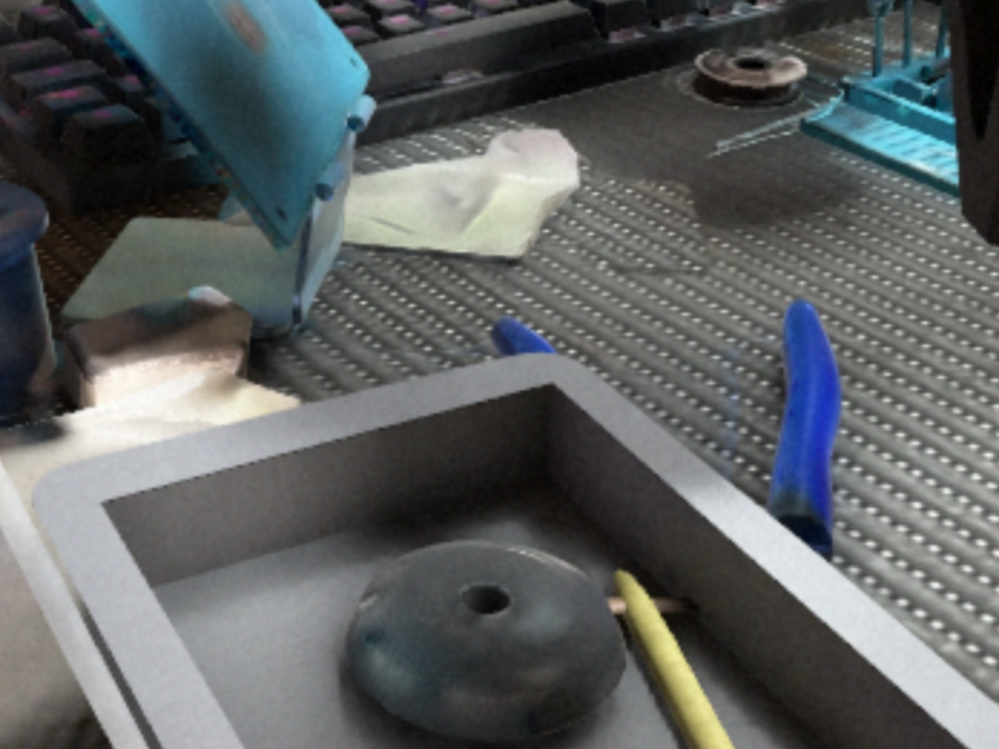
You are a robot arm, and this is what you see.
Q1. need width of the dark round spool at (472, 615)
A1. Somewhere near 4.8 centimeters.

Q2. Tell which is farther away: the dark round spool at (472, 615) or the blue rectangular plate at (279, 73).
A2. Looks like the blue rectangular plate.

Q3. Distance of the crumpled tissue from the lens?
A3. Close to 43.1 centimeters.

